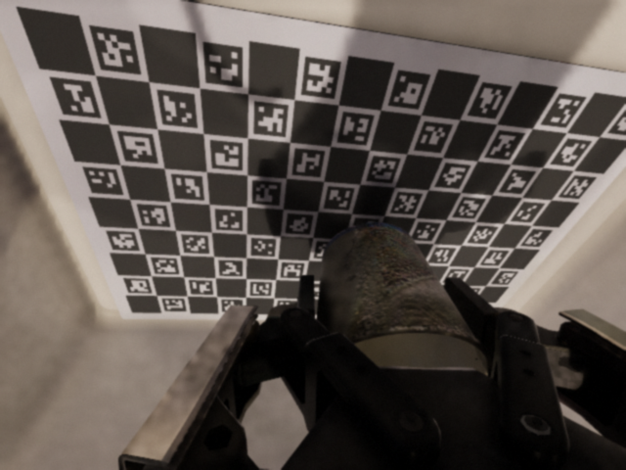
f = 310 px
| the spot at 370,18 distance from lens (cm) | 12.5 |
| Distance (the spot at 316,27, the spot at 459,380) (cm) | 13.1 |
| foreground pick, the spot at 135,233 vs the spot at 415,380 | spot at 415,380 |
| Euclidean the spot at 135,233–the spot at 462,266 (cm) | 21.3 |
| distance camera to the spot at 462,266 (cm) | 22.3 |
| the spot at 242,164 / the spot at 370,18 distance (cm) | 8.4 |
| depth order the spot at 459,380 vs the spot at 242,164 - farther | spot at 242,164 |
